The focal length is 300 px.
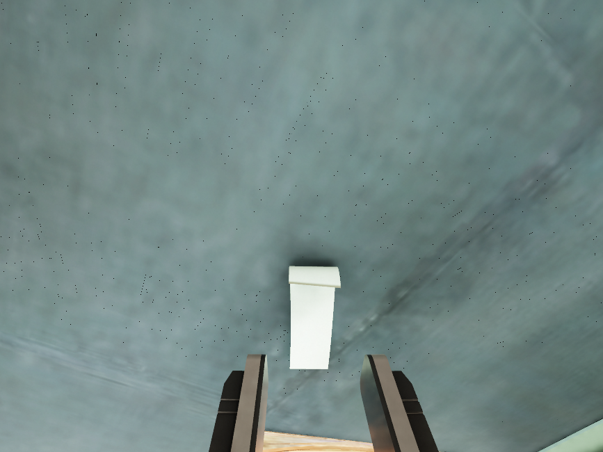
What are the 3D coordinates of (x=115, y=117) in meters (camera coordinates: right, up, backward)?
(-0.058, 0.033, -0.092)

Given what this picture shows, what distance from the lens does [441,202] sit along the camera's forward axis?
0.110 m

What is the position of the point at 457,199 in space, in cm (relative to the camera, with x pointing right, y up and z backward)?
(5.6, 0.9, -10.9)

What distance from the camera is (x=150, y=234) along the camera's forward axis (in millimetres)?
112

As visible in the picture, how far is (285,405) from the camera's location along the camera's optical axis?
0.552ft

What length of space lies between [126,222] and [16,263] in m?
0.053

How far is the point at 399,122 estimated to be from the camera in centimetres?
9.6

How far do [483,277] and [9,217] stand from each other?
187mm

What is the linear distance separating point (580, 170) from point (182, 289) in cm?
15.4

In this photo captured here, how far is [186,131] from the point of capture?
0.095 meters

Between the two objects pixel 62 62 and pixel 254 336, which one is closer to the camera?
pixel 62 62

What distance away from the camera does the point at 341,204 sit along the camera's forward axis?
4.27 inches

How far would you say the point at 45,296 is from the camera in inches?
4.90

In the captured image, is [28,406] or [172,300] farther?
[28,406]

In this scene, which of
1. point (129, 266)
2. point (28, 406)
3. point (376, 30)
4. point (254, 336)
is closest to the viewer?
point (376, 30)

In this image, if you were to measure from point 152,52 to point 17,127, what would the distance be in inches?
2.03

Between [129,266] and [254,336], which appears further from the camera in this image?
[254,336]

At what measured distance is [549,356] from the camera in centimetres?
15.3

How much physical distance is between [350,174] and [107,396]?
179 mm

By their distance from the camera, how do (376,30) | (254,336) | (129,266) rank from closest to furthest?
(376,30) → (129,266) → (254,336)

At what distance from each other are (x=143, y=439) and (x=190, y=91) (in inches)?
8.38

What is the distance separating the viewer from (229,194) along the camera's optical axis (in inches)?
4.14

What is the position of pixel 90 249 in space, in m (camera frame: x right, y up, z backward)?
(-0.083, -0.010, -0.114)
